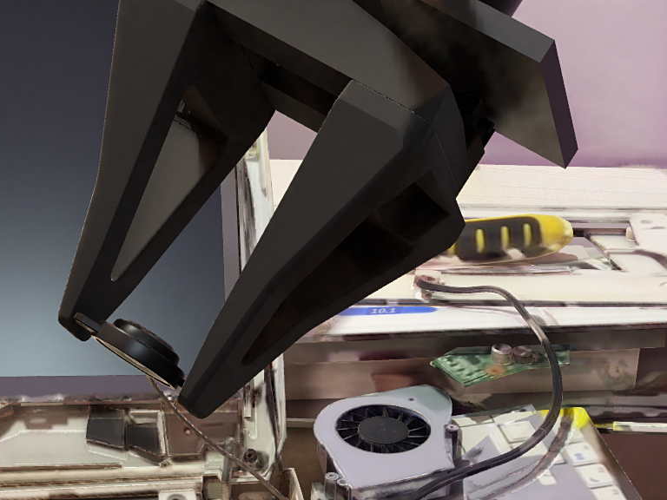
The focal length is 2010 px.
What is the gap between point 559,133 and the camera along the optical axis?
45.2 centimetres

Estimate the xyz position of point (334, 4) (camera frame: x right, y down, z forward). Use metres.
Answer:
(0.000, -0.052, 0.428)

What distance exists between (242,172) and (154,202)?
222mm

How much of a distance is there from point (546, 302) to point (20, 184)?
0.20 metres

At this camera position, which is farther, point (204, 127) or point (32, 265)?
point (32, 265)

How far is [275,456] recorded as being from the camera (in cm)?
65.6

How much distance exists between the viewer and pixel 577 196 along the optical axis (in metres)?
0.87

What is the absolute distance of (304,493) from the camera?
69.5 centimetres

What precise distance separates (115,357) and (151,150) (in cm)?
22.9

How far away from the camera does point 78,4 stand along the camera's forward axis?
68.3 cm

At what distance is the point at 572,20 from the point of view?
94.3cm

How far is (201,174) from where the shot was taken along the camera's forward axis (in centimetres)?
46.8

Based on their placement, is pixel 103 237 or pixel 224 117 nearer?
pixel 103 237

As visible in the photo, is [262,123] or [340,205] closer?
[340,205]

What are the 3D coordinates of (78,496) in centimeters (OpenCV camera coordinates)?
(-8.2, 7.9, 64.4)

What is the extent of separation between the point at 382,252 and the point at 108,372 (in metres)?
0.21

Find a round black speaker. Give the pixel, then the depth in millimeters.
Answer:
(131, 345), 431 millimeters

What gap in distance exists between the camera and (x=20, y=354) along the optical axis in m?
0.65
